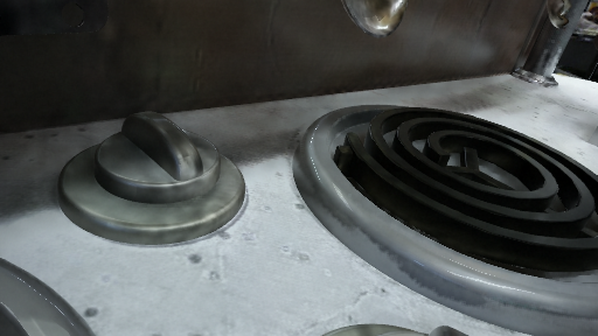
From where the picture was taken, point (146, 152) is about 0.118 metres away.
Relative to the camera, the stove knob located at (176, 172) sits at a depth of 0.109 metres.
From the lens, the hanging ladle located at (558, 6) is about 0.241 metres away.
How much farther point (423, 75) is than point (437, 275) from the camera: 0.198 metres.
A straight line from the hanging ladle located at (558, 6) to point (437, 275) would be 0.217 metres long.
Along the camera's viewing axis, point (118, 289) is 0.090 metres out.
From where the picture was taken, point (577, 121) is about 0.300 metres away.
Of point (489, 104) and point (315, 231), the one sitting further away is point (489, 104).
